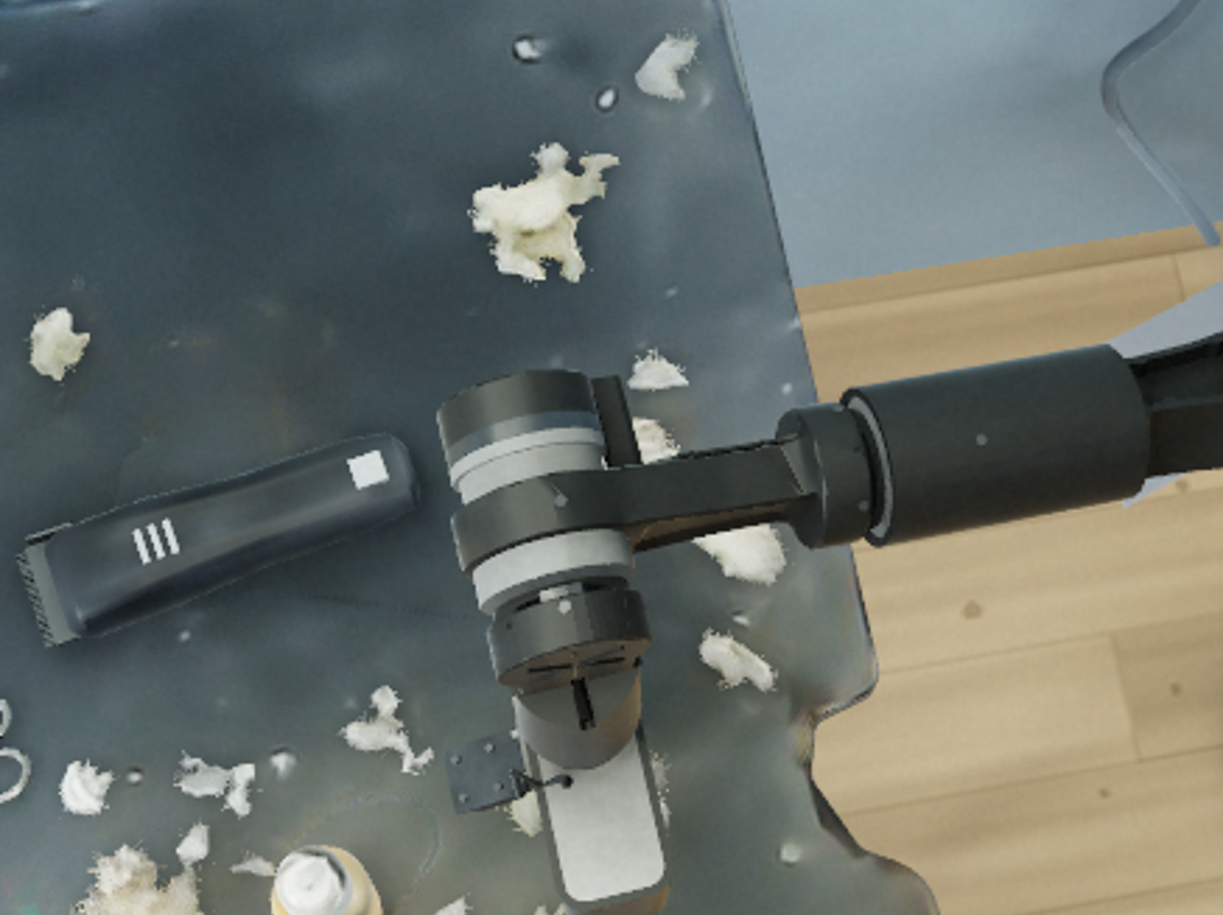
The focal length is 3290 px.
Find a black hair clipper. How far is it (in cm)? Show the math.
Pixel: (90, 558)
Edge pixels: (30, 597), (413, 469)
Apparent span = √((413 - 30)² + (597 - 469)²) = 404 px
Physical span ≈ 17.7 cm
Distance from the camera = focal length × physical span / apparent span = 3290 × 17.7 / 404 = 144.1 cm
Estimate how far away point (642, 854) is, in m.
1.268
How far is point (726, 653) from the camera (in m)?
1.480
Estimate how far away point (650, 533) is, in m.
1.183
